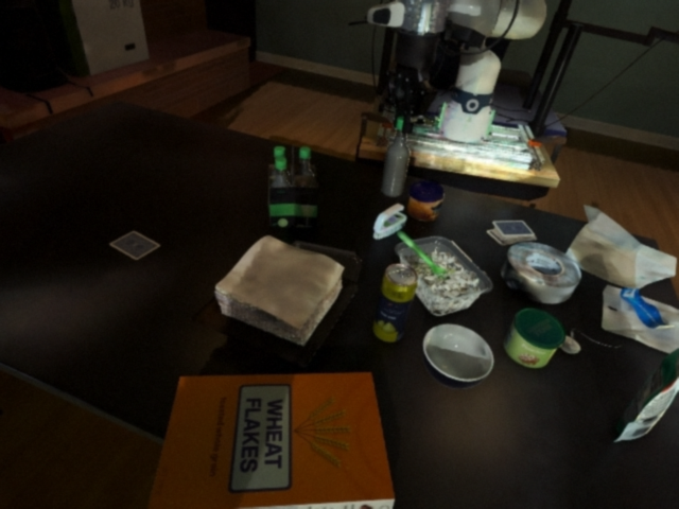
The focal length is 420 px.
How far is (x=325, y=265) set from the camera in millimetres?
784

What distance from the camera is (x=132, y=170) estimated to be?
1155 millimetres

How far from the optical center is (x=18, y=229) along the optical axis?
3.009ft

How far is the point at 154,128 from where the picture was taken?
4.495ft

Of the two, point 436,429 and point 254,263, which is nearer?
point 436,429

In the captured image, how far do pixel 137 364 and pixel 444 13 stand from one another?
2.474ft

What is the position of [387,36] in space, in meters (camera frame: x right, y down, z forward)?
(0.179, -0.806, 1.550)

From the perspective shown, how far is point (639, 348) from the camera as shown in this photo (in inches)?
31.77

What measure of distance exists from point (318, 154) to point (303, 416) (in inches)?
36.47

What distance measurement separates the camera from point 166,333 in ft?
2.411

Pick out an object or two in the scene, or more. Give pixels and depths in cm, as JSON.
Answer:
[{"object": "white brush", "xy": [387, 222], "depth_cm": 101.7}, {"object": "paper sheet", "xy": [612, 255], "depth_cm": 104.1}, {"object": "green capped bottle", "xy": [397, 160], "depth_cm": 84.3}, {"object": "green container", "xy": [533, 327], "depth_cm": 73.5}]

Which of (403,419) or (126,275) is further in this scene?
(126,275)

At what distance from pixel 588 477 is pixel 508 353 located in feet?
0.719

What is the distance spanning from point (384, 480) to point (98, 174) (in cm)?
104.9

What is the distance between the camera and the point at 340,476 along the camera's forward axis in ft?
1.707

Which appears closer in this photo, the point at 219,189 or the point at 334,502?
the point at 334,502

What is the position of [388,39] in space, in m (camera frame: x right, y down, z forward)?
(0.183, -0.797, 1.555)

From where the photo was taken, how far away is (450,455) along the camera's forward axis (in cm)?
61.0
